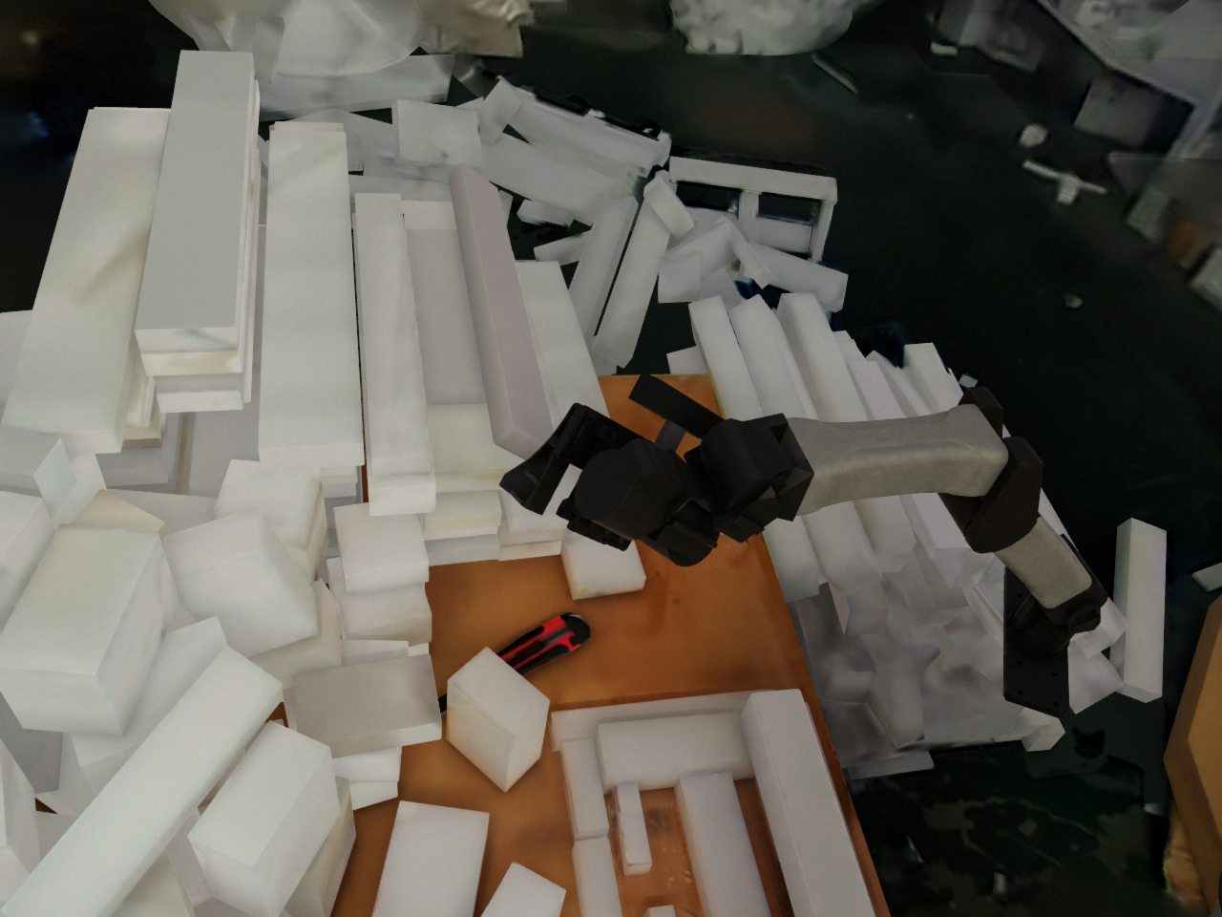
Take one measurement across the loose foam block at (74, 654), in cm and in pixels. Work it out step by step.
Physical size ≈ 14.5 cm
Edge pixels: (44, 730), (125, 530)
Size in the image = √((125 − 44)² + (730 − 530)²) = 216 px
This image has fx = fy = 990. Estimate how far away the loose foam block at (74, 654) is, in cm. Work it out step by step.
Depth = focal length × physical size / size in the image = 990 × 14.5 / 216 = 66.5 cm
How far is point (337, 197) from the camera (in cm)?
103.2
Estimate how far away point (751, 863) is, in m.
0.903
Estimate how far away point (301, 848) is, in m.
0.731
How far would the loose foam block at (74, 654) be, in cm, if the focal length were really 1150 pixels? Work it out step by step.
Depth = focal length × physical size / size in the image = 1150 × 14.5 / 216 = 77.2 cm
